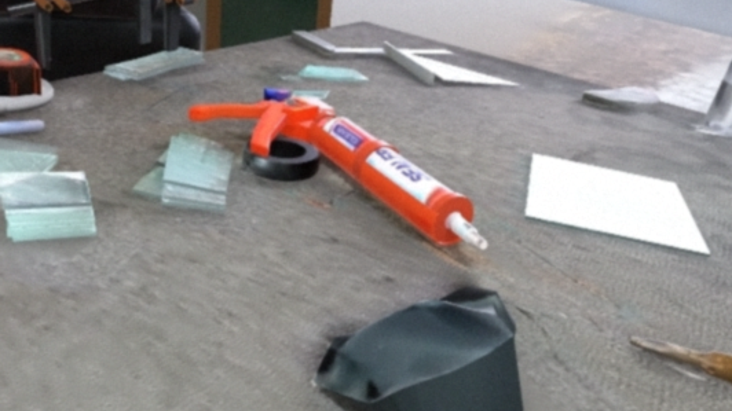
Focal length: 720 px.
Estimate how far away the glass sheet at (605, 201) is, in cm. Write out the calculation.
Real span: about 20.1 cm
Edges: (528, 185), (694, 220)
Span in the image = sqrt((694 - 528)^2 + (220 - 185)^2) = 170 px
Distance from the camera = focal length * real span / span in the image = 720 * 20.1 / 170 = 85.1 cm
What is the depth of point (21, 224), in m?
0.573
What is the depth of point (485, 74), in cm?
130.9
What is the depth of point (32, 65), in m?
0.818
